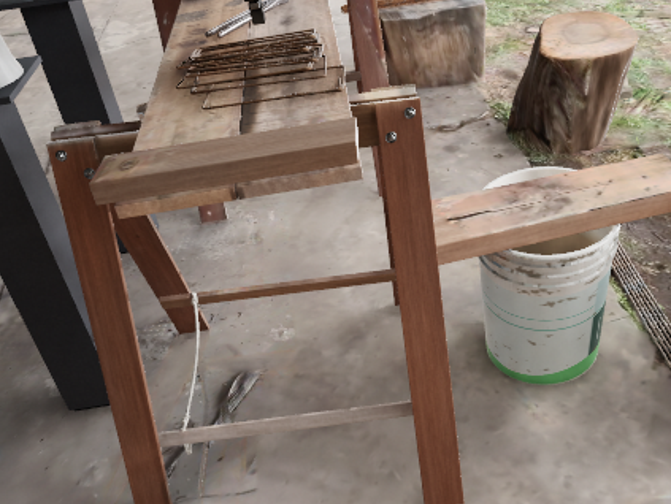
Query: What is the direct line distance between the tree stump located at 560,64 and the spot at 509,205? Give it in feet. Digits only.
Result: 3.2
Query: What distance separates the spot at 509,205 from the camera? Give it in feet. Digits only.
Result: 4.9
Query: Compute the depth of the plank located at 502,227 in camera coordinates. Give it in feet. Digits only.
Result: 4.7
